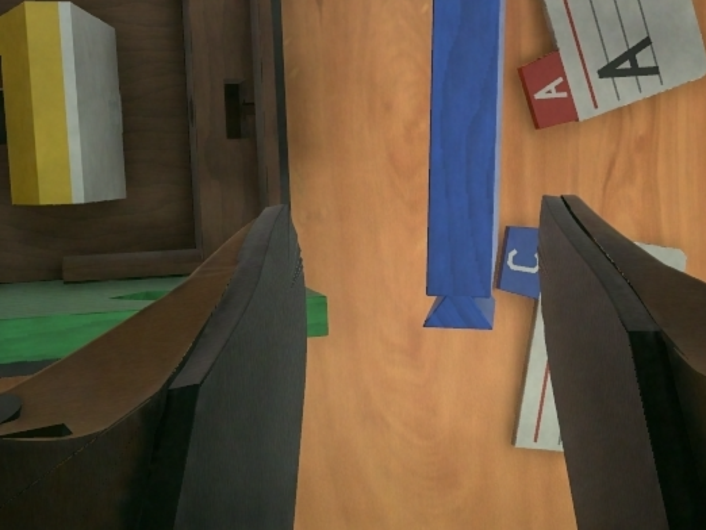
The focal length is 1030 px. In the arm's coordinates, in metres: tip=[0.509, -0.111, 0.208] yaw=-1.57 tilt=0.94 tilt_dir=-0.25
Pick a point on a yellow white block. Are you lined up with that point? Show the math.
Yellow white block: at (66, 104)
Spot straight below the gripper: (230, 187)
Gap right in the image: about -0.045 m
Gap up in the image: about 0.025 m
Image right, in the arm's axes = (cos(yaw), sin(yaw)) = (cos(-1.57), sin(-1.57)) = (0.001, -1.000)
Image up, in the arm's axes = (-sin(yaw), cos(yaw)) = (1.000, 0.001)
Move = gap right * image right + gap up * image up = -0.045 * (0.001, -1.000) + 0.025 * (1.000, 0.001) = (0.025, 0.045) m
New position = tip + move = (0.509, -0.111) + (0.025, 0.045) = (0.534, -0.066) m
Length of the move = sqrt(0.025^2 + 0.045^2) = 0.051 m
Lined up (within 0.02 m)? 0.051 >= 0.02, so no
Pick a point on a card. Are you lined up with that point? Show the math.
Card: at (622, 34)
Spot straight below the gripper: (230, 187)
Gap right in the image: about 0.158 m
Gap up in the image: about 0.049 m
Image right, in the arm's axes = (cos(yaw), sin(yaw)) = (cos(-1.57), sin(-1.57)) = (0.001, -1.000)
Image up, in the arm's axes = (-sin(yaw), cos(yaw)) = (1.000, 0.001)
Move = gap right * image right + gap up * image up = 0.158 * (0.001, -1.000) + 0.049 * (1.000, 0.001) = (0.049, -0.158) m
New position = tip + move = (0.509, -0.111) + (0.049, -0.158) = (0.558, -0.269) m
Length of the move = sqrt(0.049^2 + (-0.158)^2) = 0.165 m
Lined up (within 0.02 m)? 0.165 >= 0.02, so no
